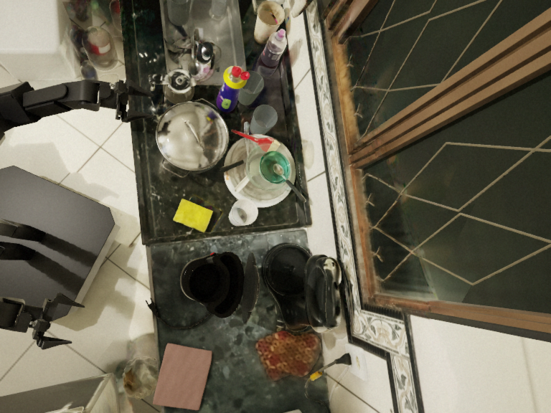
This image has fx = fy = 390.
Q1. i need the depth for the steel cookware at 198,144
A1. Its depth is about 1.27 m.

Q2. the yellow sponge at 189,216 further than 2 m from cam
A2. No.

Q3. Between the coffee maker at 214,276 and the black stand mixer at 295,285, what's the distance?
A3. My estimate is 0.33 m.

Q4. What's the length of the vector from the steel cookware at 198,144 to the pink cloth at 179,373?
A4. roughly 0.74 m

Q5. What's the z-distance of the spot at pixel 32,257 from the camera?
A5. The depth is 1.86 m.

Q6. What's the depth of the black stand mixer at 295,285 in this frame?
A6. The camera is 1.39 m from the black stand mixer at 295,285.

Q7. Next, the distance between the yellow sponge at 189,216 and the spot at pixel 59,282.
A7. They're about 0.96 m apart.

Q8. What's the depth to the spot at pixel 59,282?
A8. Depth: 1.88 m.

